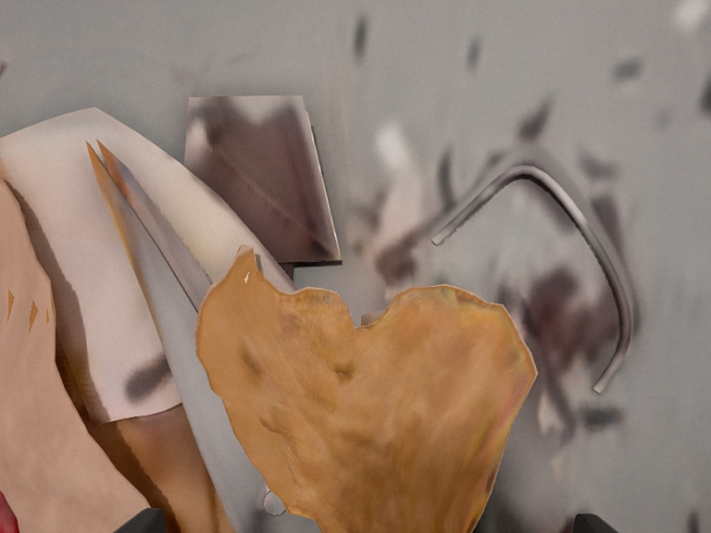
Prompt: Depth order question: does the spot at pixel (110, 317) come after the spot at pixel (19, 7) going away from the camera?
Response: nope

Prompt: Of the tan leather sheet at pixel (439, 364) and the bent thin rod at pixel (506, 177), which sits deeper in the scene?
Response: bent thin rod

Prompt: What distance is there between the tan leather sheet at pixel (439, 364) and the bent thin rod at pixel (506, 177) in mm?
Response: 72

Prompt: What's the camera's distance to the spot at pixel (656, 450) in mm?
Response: 209

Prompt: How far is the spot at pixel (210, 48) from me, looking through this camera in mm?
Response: 252

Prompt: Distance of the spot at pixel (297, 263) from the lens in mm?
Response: 231

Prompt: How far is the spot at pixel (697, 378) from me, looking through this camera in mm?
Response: 213

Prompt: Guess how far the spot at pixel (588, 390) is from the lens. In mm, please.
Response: 214

